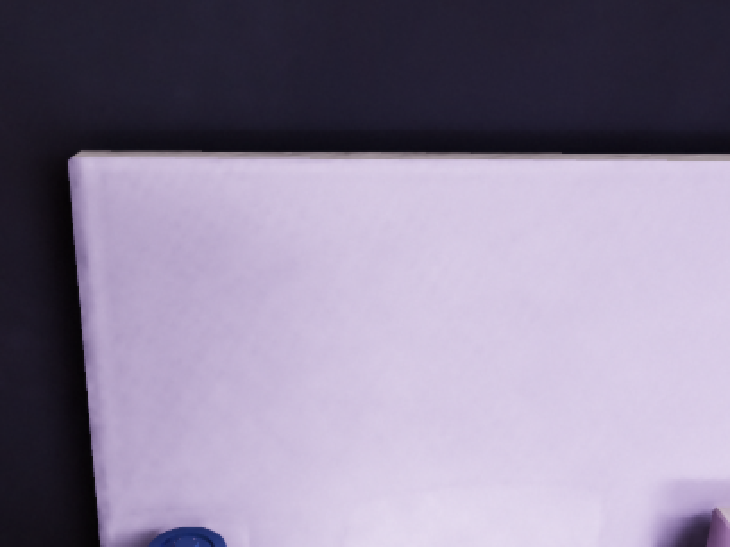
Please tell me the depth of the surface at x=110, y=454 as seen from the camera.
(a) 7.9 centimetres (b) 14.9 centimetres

b

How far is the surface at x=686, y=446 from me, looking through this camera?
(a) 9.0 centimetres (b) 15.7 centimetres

b

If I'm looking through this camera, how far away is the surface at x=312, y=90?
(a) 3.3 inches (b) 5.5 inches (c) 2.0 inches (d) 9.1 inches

b

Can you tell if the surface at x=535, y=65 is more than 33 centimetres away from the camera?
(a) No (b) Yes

a

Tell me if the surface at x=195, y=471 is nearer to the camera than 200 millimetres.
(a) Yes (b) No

a

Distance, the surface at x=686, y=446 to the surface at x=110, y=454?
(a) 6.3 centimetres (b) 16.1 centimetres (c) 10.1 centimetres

c

